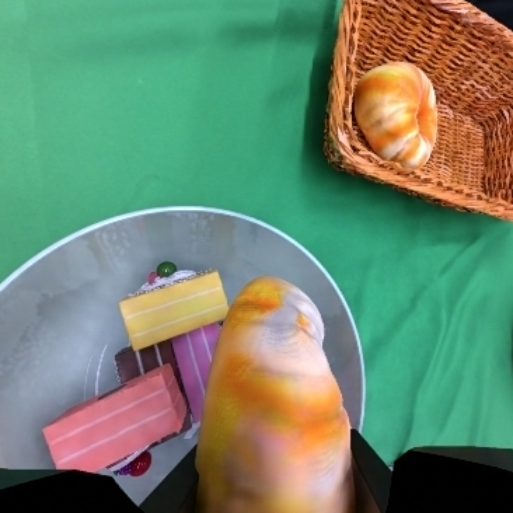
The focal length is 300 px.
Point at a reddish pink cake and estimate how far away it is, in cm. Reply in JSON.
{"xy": [73, 445], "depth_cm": 15.8}
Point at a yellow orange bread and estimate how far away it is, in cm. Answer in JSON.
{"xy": [260, 445], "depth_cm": 7.8}
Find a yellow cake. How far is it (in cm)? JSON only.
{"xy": [140, 311], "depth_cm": 18.8}
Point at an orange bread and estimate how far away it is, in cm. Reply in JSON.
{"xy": [397, 89], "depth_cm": 26.9}
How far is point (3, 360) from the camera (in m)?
0.14
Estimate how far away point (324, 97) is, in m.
0.32
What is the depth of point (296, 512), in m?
0.07
